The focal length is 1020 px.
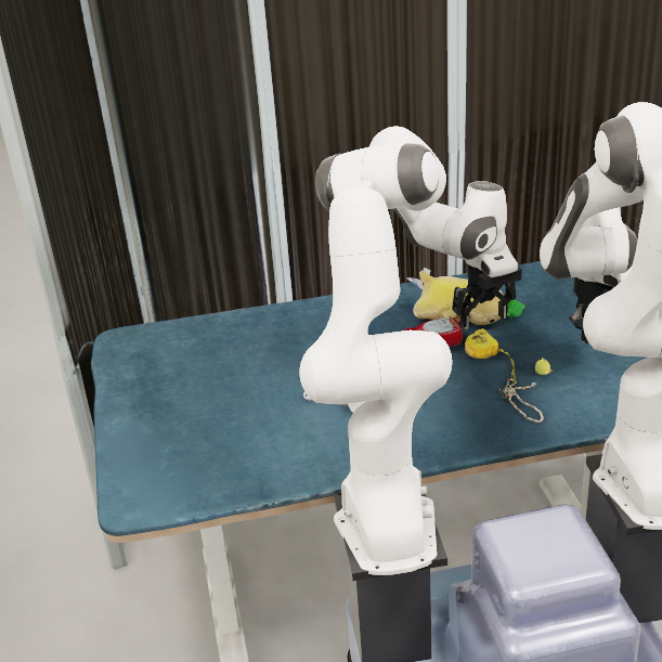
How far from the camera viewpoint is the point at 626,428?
1859 millimetres

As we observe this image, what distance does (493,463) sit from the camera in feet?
6.694

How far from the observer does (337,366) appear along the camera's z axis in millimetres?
1668

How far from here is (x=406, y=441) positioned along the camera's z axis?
1.773 m

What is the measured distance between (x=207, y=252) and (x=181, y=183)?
0.198m

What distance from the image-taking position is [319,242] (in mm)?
2607

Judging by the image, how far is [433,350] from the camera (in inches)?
66.38

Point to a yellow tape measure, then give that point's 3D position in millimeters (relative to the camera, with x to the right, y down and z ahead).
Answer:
[481,341], at (341, 25, 2313)

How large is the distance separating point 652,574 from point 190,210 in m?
1.435

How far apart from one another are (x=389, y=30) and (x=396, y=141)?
71.3 centimetres

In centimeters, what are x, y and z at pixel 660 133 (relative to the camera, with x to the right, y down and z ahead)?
(51.0, -30.5, 157.9)

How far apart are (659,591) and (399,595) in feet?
1.765

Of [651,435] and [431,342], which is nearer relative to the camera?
[431,342]

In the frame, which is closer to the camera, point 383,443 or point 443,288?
point 383,443

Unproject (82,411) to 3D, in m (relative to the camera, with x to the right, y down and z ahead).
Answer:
(-0.620, 0.200, 2.554)

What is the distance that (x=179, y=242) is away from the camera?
2754 mm

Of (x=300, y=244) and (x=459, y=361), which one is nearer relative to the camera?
(x=459, y=361)

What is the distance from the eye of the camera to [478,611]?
1817 millimetres
